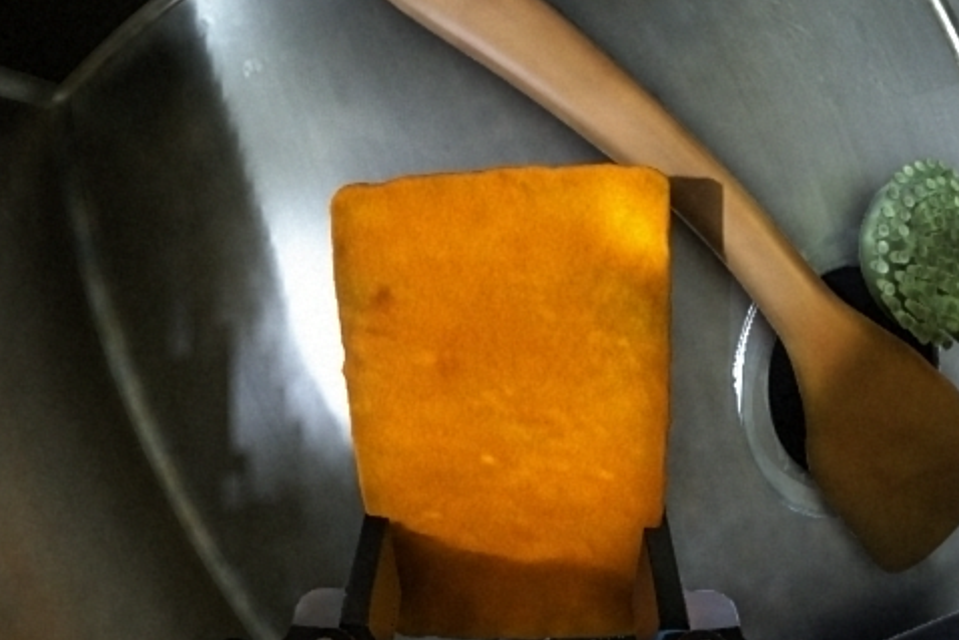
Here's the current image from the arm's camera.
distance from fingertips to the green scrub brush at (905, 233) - 14.9 cm
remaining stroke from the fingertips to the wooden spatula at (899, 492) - 1.7 cm
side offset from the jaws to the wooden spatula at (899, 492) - 15.6 cm right
